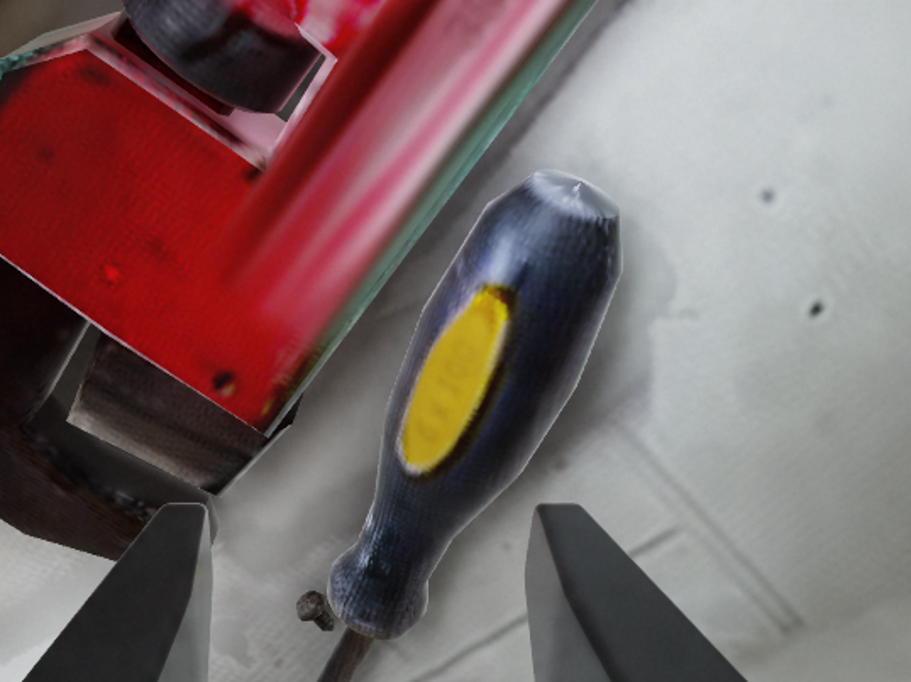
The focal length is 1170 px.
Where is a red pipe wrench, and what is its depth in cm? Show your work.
Location: (241, 220)
Opposite edges: (49, 32), (390, 275)
Size in the image = sqrt((390 - 49)^2 + (275 - 32)^2) = 419 px
True size: about 6.3 cm
Depth = focal length * true size / size in the image = 1170 * 6.3 / 419 = 17.6 cm
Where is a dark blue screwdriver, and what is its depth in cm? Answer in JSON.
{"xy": [524, 354], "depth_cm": 18.0}
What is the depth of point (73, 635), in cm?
8.9
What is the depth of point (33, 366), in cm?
20.7
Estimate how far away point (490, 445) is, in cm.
19.1
